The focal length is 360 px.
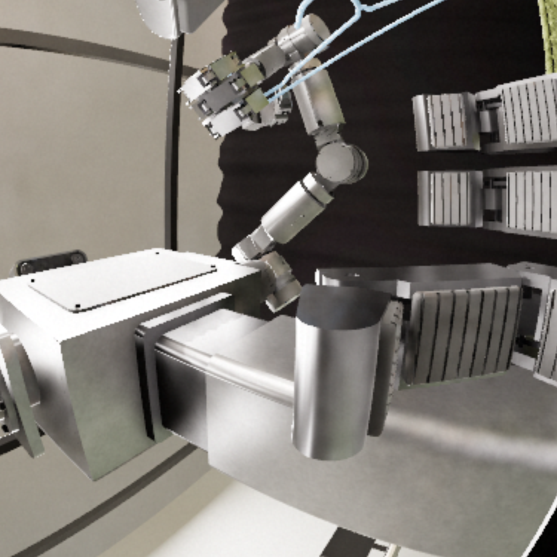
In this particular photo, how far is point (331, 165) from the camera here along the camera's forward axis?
2.019 ft

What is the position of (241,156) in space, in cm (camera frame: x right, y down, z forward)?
(-15.9, -53.0, 150.8)

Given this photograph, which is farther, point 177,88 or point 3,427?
point 177,88

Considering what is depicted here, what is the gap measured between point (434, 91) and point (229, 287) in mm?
1061

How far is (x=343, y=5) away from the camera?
1.12 meters

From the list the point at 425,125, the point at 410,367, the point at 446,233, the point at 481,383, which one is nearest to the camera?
the point at 410,367

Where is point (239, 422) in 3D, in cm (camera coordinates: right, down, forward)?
(-3.1, 12.3, 29.1)

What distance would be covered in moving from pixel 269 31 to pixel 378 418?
162.4 centimetres

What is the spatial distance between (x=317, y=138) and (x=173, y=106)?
0.89 m

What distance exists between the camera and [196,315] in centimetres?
39.2

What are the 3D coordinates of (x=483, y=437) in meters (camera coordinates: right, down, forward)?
(0.136, 0.108, 0.199)

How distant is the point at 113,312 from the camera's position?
13.02 inches

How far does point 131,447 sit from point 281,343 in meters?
0.21

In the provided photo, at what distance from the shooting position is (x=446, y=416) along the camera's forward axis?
22.3cm

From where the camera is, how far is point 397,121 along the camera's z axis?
1167mm

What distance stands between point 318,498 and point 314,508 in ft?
0.06

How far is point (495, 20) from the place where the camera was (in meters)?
0.86

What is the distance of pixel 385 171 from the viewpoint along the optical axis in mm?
1218

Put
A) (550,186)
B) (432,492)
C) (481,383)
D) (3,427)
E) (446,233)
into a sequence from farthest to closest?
(446,233), (3,427), (481,383), (432,492), (550,186)

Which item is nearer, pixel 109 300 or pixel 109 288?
pixel 109 300

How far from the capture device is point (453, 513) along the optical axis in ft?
0.69

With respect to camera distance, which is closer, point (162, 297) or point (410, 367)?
point (410, 367)

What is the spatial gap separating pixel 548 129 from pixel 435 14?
135.1cm
